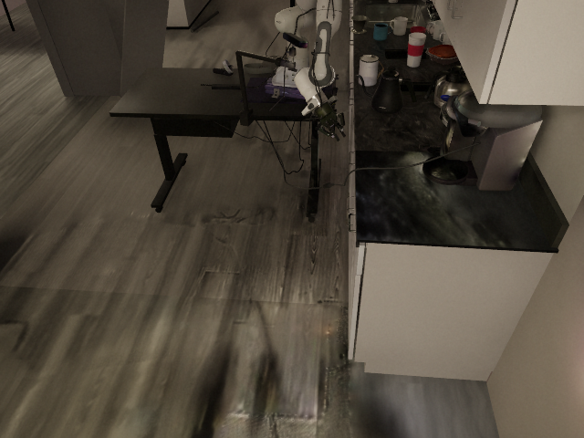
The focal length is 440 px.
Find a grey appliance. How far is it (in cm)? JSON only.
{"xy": [498, 153], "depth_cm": 149.6}
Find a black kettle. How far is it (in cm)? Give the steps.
Pixel: (380, 100)
Endpoints: (384, 113), (386, 78)
Apparent span = sqrt((386 - 384)**2 + (113 - 78)**2) = 35 px
Physical span ~ 15.5 cm
Depth = focal length * physical span / apparent span = 440 * 15.5 / 35 = 194.9 cm
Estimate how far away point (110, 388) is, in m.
2.01
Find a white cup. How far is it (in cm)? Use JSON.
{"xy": [412, 60], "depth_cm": 239.8}
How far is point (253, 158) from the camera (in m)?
3.35
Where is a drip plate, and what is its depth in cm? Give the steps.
Pixel: (436, 168)
Endpoints: (425, 163), (466, 173)
Apparent span = sqrt((466 - 425)**2 + (173 - 163)**2) = 42 px
Physical span ~ 15.3 cm
Depth = focal length * physical span / apparent span = 440 * 15.3 / 42 = 160.3 cm
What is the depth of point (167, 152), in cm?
291.2
